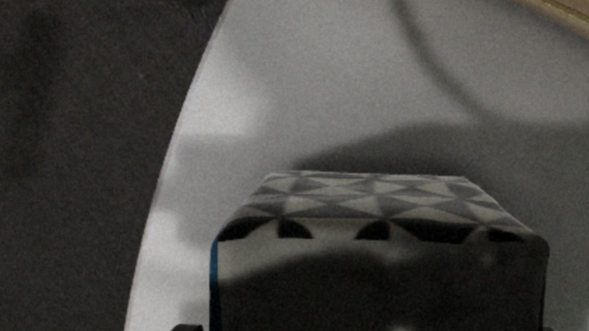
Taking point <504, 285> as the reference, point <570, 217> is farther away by 7 centimeters.
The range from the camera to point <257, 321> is 11 centimeters.
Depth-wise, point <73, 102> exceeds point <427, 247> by 90 centimeters.
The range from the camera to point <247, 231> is 11 centimeters.
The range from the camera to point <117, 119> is 99 centimeters.
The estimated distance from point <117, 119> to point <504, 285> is 98 centimeters.
